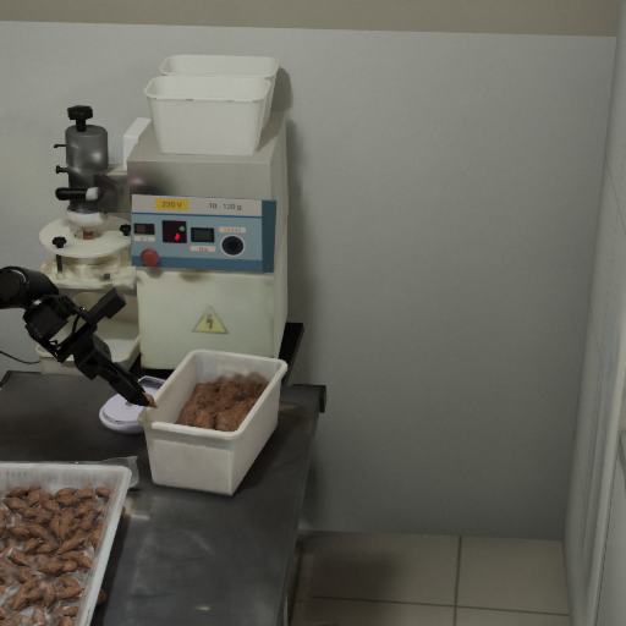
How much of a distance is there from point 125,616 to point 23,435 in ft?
2.316

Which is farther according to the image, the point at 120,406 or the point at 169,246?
the point at 169,246

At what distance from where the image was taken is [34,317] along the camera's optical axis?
2776mm

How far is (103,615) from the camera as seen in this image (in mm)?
2635

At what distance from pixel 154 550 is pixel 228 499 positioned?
0.733 feet

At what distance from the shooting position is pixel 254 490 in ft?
9.876

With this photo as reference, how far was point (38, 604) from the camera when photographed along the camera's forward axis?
2624 mm

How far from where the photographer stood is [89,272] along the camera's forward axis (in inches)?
146.19

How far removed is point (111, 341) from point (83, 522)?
1.218 m

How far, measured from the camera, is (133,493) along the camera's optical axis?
9.848ft

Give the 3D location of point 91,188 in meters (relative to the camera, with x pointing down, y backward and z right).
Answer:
(-0.306, -3.621, -0.546)

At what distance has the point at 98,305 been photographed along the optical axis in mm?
2806

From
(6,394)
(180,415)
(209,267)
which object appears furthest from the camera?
(209,267)

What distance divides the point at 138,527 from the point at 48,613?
332mm

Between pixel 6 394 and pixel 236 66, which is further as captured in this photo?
pixel 236 66

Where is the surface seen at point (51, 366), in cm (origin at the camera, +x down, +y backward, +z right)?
(13.8, -380.9, -67.6)

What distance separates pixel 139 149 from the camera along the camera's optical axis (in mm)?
3577

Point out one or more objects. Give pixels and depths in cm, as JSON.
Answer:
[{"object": "deep white tub", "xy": [187, 467], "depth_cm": 297.7}, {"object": "cream food machine", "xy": [202, 136], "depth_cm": 350.4}]
